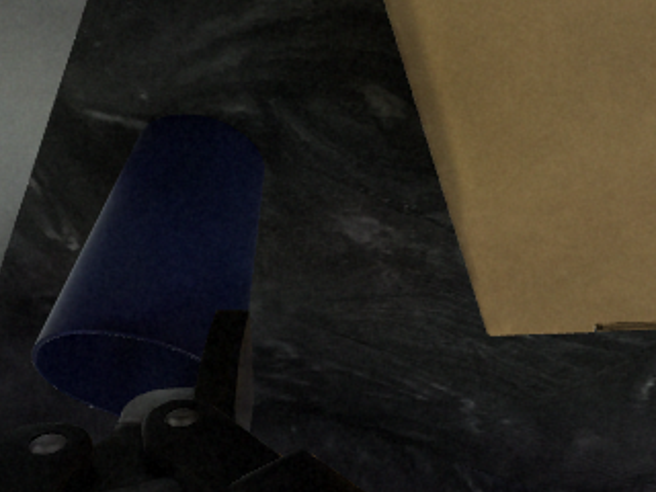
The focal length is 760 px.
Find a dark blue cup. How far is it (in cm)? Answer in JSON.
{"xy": [195, 228], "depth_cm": 29.9}
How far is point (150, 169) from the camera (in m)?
0.317
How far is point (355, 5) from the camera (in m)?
0.280
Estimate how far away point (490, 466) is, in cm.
62.8
